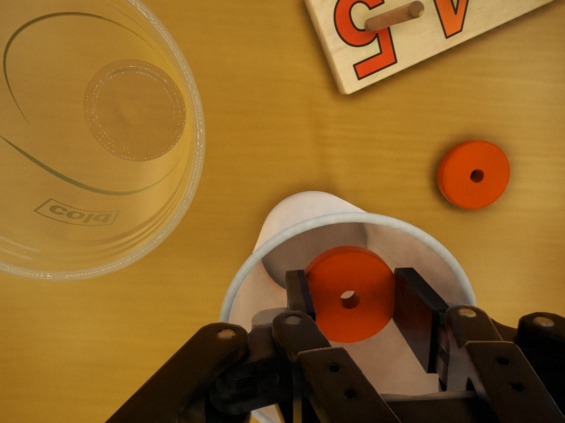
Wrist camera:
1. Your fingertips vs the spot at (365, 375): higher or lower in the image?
In the image, the fingertips appear higher than the spot at (365, 375).
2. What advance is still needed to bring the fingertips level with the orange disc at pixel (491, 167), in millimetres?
77mm more.
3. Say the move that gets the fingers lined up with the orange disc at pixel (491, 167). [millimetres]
Approximately 92mm right and 34mm up.
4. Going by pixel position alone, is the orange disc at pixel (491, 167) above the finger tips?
Yes.
